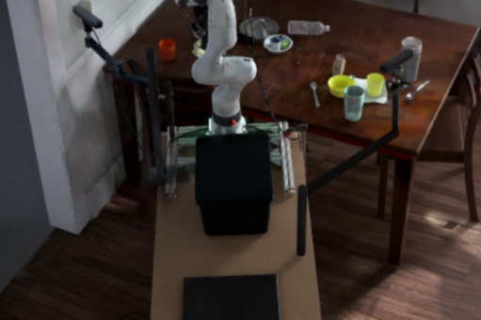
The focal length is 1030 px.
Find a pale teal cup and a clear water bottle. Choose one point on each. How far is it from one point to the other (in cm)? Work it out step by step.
Pale teal cup: at (351, 99), depth ≈ 438.3 cm
Clear water bottle: at (312, 25), depth ≈ 495.1 cm
Difference in the image plane ≈ 36.8 cm
Depth difference = 495.1 - 438.3 = 56.8 cm
Total distance = √(difference in the image plane² + depth difference²) = √(36.8² + 56.8²) = 67.7 cm
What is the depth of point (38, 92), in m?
4.545
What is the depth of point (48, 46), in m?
4.362
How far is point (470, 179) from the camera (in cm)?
485.2
